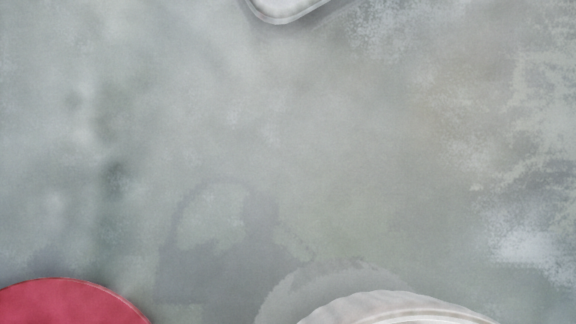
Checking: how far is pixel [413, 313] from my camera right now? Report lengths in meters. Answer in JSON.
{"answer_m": 0.163}
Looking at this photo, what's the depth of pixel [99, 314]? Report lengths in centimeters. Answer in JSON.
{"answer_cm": 24.1}
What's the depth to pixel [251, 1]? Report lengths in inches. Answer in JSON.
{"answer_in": 9.2}
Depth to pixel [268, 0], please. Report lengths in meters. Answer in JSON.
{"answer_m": 0.232}
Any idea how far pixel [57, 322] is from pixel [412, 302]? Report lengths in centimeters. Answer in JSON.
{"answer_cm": 13.5}
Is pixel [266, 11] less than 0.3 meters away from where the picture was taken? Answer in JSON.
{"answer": true}
